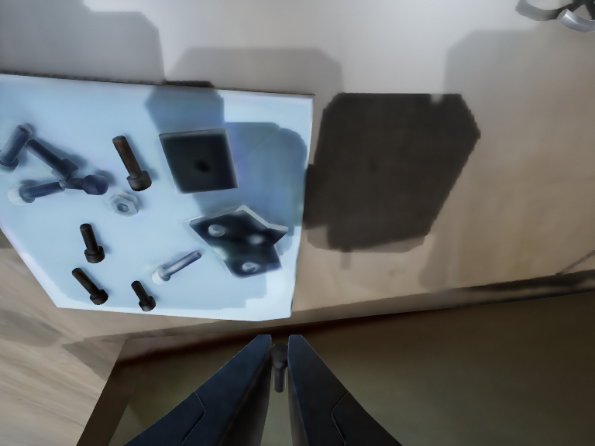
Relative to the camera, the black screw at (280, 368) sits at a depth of 10 cm.
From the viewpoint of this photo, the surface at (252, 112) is 10 cm away.
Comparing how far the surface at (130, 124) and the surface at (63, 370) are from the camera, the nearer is the surface at (130, 124).
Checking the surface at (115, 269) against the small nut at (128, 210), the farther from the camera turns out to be the surface at (115, 269).
